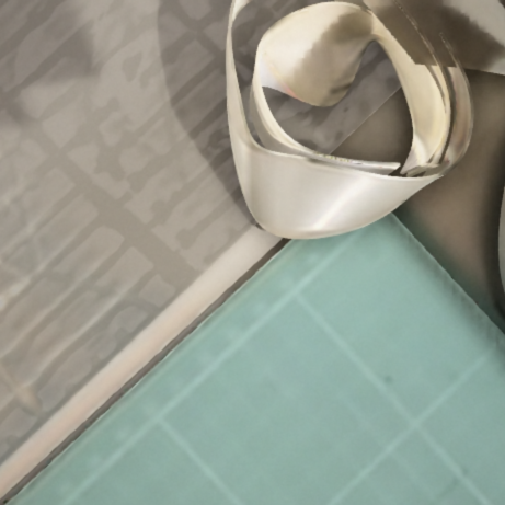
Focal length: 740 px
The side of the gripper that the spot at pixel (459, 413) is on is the right.
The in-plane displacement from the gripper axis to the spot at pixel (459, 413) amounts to 4.8 cm to the right and 10.7 cm down.
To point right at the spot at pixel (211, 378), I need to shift 2.1 cm to the left and 9.5 cm down.
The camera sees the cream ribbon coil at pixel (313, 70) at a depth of 19.7 cm.
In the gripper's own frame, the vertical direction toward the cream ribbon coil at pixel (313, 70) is down.
